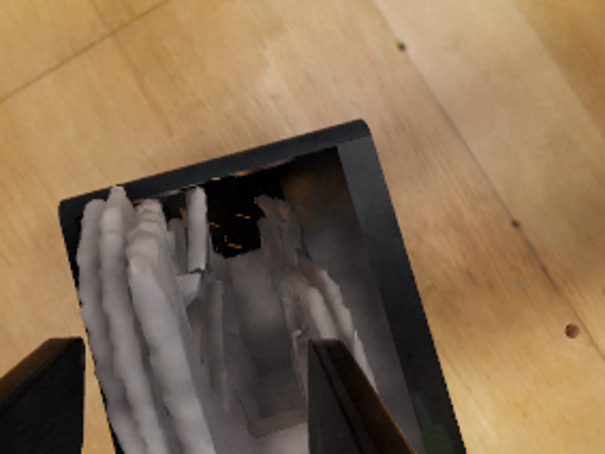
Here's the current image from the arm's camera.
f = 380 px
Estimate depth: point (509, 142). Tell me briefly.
25.1 centimeters.
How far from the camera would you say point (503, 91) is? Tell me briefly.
Around 24.6 centimeters.
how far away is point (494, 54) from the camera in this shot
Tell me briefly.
24.2 centimeters.
